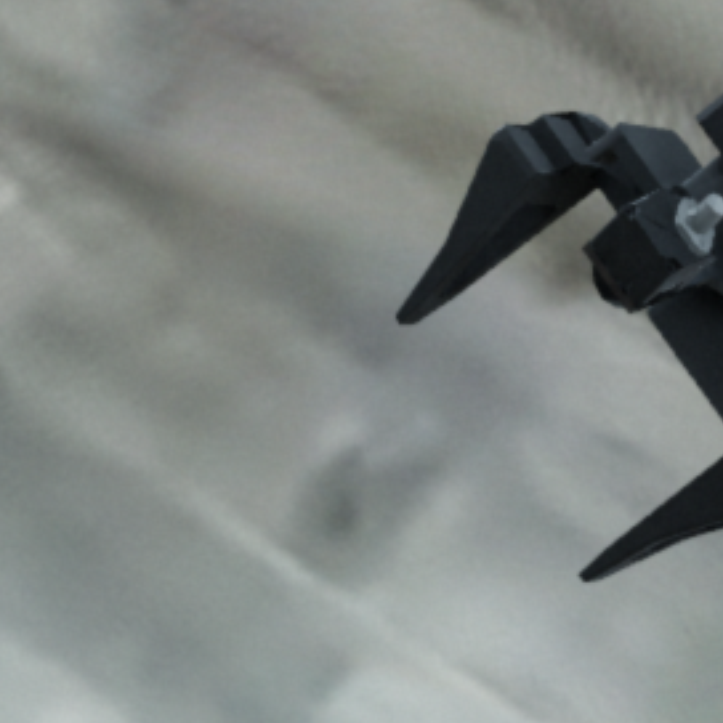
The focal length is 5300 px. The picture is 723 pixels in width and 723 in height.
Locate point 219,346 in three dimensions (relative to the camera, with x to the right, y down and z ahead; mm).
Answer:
(-65, -7, 2438)

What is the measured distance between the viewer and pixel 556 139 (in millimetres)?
1666

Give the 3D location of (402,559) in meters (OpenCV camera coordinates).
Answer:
(0.019, 0.089, 2.392)

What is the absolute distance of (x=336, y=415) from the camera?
2424 mm

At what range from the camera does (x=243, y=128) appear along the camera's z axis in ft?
8.175

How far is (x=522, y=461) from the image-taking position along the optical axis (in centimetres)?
241.6

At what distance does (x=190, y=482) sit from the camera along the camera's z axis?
240.6 cm

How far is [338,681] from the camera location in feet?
7.753

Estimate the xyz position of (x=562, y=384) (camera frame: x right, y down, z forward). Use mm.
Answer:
(92, 10, 2435)

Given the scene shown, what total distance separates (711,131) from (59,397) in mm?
834

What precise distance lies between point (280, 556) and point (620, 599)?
0.155 meters

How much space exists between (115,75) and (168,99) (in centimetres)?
2.8

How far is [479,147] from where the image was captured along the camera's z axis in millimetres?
2491

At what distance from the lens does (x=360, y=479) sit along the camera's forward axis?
2410mm

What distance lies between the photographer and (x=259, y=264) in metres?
2.459
